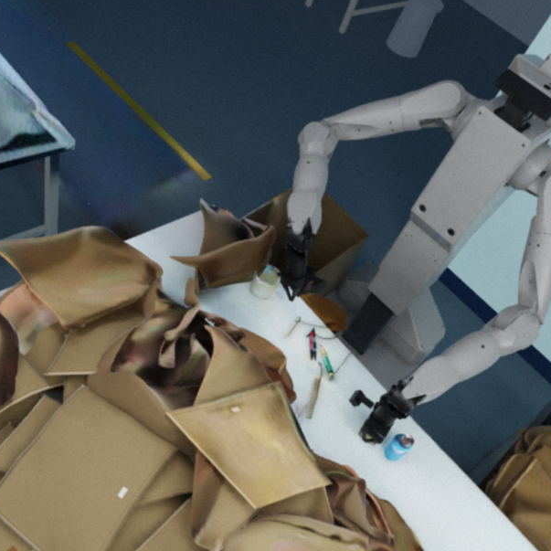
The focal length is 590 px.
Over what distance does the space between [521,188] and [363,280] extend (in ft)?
3.153

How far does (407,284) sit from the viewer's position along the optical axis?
2.177m

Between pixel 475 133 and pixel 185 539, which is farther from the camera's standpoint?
pixel 475 133

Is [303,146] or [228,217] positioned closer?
[303,146]

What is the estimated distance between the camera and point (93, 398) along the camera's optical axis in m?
1.391

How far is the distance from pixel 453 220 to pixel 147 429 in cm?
112.0

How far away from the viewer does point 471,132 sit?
66.68 inches

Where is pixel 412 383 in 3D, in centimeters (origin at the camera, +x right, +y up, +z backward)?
(36.2, -28.5, -156.4)

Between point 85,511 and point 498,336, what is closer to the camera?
point 85,511

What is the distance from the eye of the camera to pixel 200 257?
1740 mm

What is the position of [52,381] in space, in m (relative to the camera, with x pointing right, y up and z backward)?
(-0.571, -0.271, -1.500)

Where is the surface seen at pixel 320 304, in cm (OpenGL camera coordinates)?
(17.2, -11.2, -226.2)

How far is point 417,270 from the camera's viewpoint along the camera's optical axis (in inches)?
83.32

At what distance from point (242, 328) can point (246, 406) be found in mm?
428

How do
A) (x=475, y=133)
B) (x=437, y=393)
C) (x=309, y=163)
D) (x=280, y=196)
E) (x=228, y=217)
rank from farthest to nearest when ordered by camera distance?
(x=280, y=196)
(x=228, y=217)
(x=309, y=163)
(x=475, y=133)
(x=437, y=393)

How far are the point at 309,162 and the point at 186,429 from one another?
35.89 inches

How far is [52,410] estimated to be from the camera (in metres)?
1.419

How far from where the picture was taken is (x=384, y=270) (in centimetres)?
222.5

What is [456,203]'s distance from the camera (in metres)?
1.823

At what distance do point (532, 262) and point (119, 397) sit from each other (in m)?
1.204

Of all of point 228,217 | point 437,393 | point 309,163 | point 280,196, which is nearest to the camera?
point 437,393

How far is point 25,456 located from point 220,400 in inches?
17.72

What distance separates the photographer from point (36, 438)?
133.2cm
